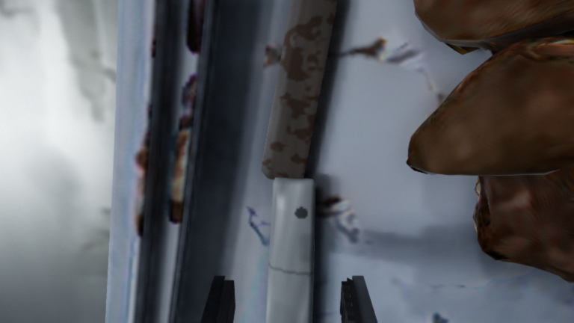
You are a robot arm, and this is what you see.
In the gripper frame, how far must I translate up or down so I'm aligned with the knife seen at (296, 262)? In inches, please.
down: 0.4
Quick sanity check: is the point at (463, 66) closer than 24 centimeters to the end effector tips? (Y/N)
Y
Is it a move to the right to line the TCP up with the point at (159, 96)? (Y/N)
N
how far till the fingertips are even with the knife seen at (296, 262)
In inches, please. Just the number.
1.3
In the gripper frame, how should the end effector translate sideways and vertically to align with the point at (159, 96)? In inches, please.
left: 1.6, up: 2.4
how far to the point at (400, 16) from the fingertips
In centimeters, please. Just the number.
10.2
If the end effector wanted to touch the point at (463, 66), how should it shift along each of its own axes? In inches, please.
right: 2.5, up: 2.6, forward: 1.8
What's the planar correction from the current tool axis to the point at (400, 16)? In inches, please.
right: 1.5, up: 3.2
